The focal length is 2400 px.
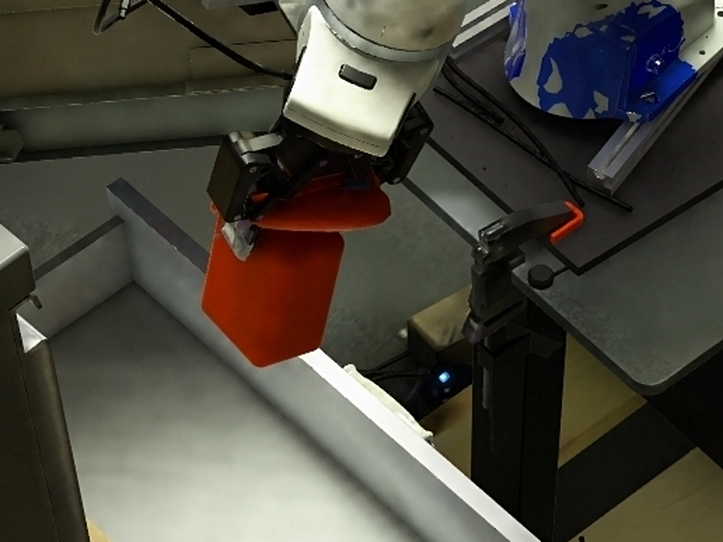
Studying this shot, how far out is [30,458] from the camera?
117.7cm

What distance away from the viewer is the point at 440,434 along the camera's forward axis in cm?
278.8

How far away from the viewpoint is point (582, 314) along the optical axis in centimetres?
206.4

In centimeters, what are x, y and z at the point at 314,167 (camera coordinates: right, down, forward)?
(-2.9, -6.3, 145.8)

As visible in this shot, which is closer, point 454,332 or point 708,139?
point 708,139

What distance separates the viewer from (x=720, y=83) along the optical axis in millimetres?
2217

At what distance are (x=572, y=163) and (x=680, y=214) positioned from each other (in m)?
0.108

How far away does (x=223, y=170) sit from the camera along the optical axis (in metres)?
1.449

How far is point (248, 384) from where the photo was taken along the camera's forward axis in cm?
204.9

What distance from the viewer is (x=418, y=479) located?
1887mm

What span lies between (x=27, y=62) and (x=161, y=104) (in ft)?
0.363

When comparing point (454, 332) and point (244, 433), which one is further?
point (454, 332)

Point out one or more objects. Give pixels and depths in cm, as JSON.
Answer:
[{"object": "cord", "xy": [507, 135], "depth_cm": 217.3}]

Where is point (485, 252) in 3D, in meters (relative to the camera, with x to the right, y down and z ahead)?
(0.107, -0.016, 2.069)

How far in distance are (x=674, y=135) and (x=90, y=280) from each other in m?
0.545

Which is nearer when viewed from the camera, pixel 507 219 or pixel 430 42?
pixel 430 42

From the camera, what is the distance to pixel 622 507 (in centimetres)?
271.7

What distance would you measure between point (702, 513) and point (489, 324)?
676 mm
